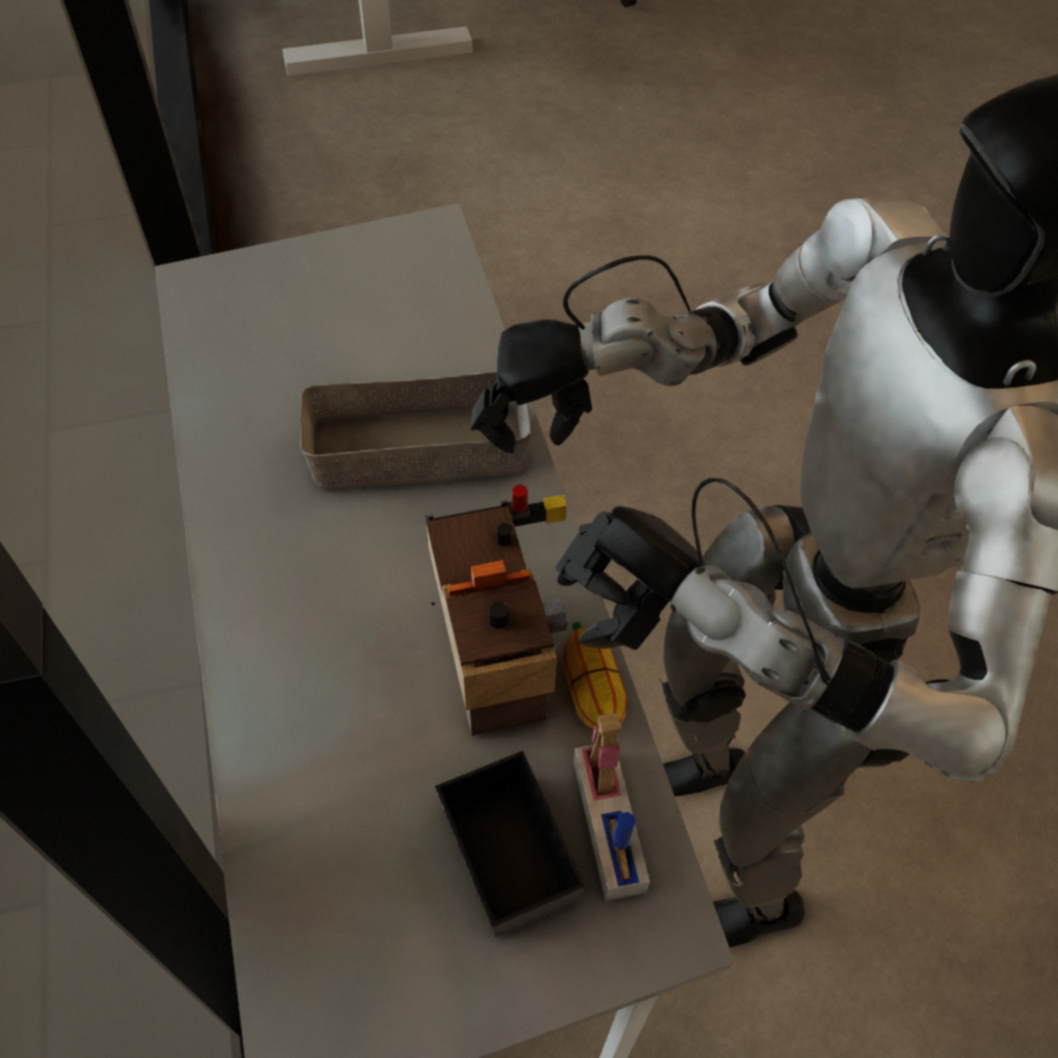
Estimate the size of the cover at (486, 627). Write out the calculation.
Actual size: about 8.0 cm
Opposite edges: (453, 634), (545, 615)
Size in pixels = sqrt((545 - 453)^2 + (634 - 615)^2) = 94 px
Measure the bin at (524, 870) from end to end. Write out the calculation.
Actual size: about 13.2 cm
Opposite edges: (481, 766), (542, 916)
Size in pixels = sqrt((542 - 481)^2 + (916 - 766)^2) = 162 px
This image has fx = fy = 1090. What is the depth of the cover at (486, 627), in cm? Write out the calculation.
Depth = focal length * actual size / size in pixels = 1090 * 8.0 / 94 = 92.8 cm
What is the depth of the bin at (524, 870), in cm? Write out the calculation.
Depth = focal length * actual size / size in pixels = 1090 * 13.2 / 162 = 88.8 cm
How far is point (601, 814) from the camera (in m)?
0.94
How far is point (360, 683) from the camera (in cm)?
104.6
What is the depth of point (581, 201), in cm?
260.7
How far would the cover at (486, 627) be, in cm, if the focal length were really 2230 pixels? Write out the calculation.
Depth = focal length * actual size / size in pixels = 2230 * 8.0 / 94 = 189.8 cm
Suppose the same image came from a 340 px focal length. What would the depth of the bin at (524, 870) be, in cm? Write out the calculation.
Depth = focal length * actual size / size in pixels = 340 * 13.2 / 162 = 27.7 cm
